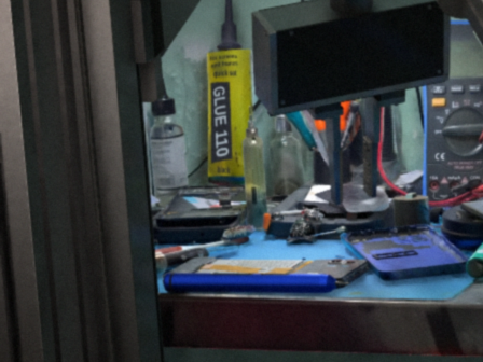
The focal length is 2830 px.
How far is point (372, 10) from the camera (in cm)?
232.9
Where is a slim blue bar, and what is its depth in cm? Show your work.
Location: (321, 282)
Edge pixels: (163, 282), (349, 282)
Size in pixels = 349 - 163 = 186 px
True size ≈ 16.1 cm
Distance = focal length × true size / size in pixels = 2830 × 16.1 / 186 = 245.0 cm
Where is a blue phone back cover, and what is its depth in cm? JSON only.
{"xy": [423, 239], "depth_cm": 252.3}
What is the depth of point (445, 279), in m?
2.376
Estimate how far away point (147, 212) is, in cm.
187.9
